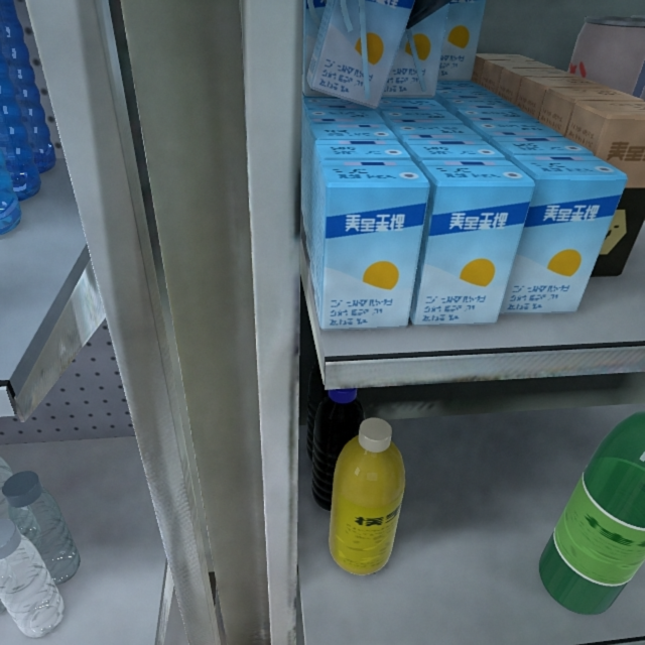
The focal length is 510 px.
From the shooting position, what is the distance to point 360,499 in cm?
51.0

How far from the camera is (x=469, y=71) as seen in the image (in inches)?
18.42

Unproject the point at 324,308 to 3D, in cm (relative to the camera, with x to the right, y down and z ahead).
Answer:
(0.1, -0.7, 27.9)

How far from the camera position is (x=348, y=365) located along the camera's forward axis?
26.9cm

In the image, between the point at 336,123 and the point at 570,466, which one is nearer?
the point at 336,123

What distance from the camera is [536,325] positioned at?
30.2 centimetres

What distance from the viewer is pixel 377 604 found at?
56.7cm

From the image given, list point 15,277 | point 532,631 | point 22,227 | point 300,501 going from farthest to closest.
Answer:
point 300,501 → point 532,631 → point 22,227 → point 15,277

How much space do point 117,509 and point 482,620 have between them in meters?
0.46

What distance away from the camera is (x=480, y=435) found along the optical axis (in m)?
0.78

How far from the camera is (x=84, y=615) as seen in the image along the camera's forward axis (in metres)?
0.55

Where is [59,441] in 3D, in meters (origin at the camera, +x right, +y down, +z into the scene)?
(-0.381, 0.173, 0.739)

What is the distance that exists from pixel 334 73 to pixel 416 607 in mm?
542

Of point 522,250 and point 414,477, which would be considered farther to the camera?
point 414,477

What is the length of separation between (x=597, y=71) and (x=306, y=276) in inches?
11.43

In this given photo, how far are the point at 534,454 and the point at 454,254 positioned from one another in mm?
588

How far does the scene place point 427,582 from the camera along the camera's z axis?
1.934 feet
